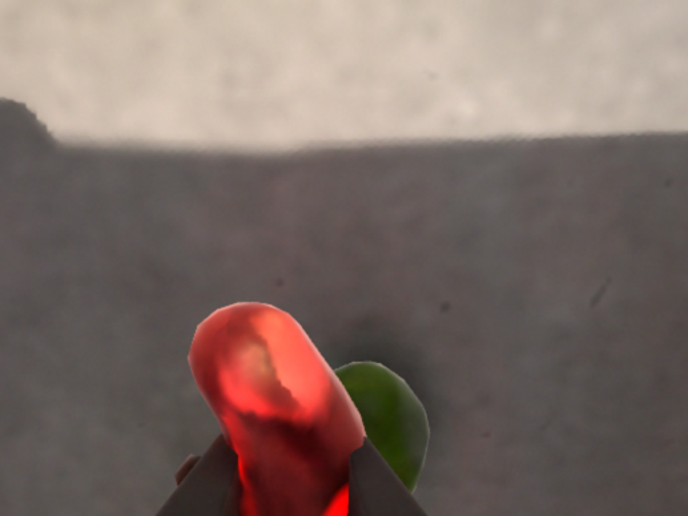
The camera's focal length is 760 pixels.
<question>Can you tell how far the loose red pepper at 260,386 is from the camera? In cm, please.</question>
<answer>Close to 9.0 centimetres.</answer>
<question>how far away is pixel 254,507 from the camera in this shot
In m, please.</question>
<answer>0.103 metres, roughly.</answer>
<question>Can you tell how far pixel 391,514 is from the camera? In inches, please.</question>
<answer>Approximately 3.3 inches.</answer>
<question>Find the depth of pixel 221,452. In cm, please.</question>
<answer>The depth is 10.0 centimetres.</answer>
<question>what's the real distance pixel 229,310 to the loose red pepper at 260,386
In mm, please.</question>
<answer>Close to 11 millimetres.</answer>
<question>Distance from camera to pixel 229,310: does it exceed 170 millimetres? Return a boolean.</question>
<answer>False</answer>
